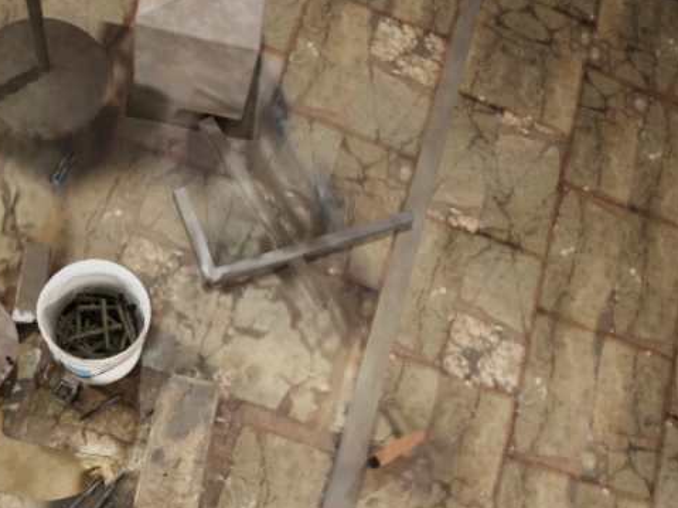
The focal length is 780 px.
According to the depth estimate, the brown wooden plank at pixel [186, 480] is 229 cm from the camera.
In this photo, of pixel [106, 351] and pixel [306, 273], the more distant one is pixel [306, 273].
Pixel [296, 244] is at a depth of 279 cm.
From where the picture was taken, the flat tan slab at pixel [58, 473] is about 233 cm away.
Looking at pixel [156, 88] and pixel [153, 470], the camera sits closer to pixel [153, 470].
